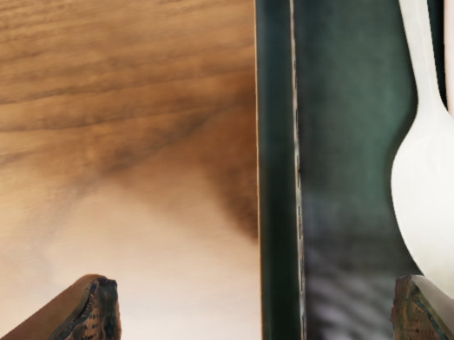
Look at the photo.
Figure out whether the surface at <323, 307> lies left or right of the hand.
[a] right
[b] left
[a]
With 2.8 cm more along my pointing direction, would I still be short of the surface at <323, 307>?
[a] Yes
[b] No
[a]
Robot, how far forward along the tool axis is the surface at <311, 27> from your fingertips?
[a] 12.7 cm
[b] 5.8 cm
[c] 2.7 cm
[a]
